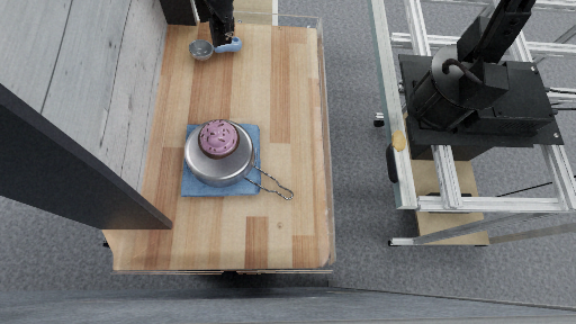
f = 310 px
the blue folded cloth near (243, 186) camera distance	41.8 cm
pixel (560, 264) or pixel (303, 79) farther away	pixel (560, 264)
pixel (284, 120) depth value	47.2 cm
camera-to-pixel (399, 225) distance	105.1 cm
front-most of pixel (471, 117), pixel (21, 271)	pixel (471, 117)
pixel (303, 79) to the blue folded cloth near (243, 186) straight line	20.5 cm
